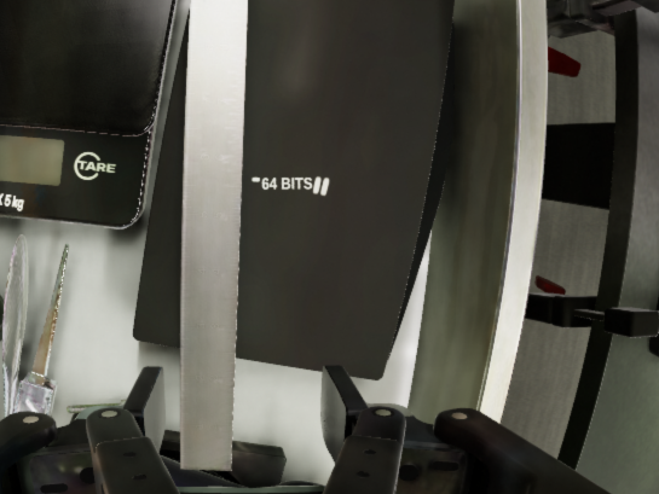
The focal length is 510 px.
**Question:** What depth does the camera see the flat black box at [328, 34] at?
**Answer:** around 22.5 centimetres

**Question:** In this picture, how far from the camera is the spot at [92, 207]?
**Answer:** around 21.7 centimetres

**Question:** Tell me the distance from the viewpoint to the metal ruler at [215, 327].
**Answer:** around 22.7 centimetres

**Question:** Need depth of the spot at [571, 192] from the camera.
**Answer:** around 49.7 centimetres

